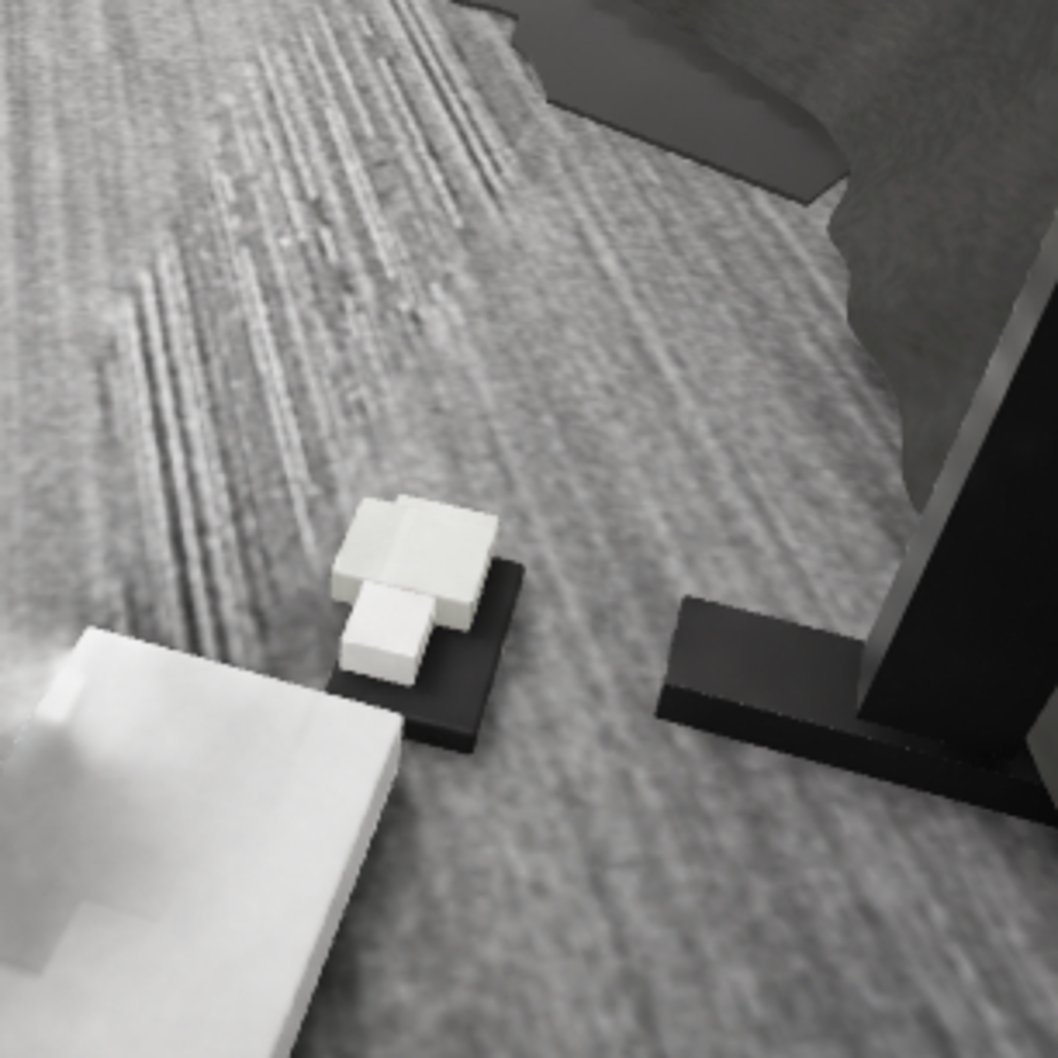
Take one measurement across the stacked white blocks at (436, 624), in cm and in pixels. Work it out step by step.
Real span ≈ 9.7 cm
Endpoints: (335, 599), (504, 641)
Span in the image = √((504 - 335)² + (641 - 599)²) = 174 px
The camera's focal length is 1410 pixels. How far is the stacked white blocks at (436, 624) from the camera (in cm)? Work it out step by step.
Depth = focal length · real span / span in the image = 1410 · 9.7 / 174 = 78.6 cm
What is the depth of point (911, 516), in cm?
90.5
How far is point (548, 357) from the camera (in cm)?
100.7
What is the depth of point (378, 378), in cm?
97.9
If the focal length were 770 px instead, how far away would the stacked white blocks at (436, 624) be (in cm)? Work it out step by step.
Depth = focal length · real span / span in the image = 770 · 9.7 / 174 = 42.9 cm
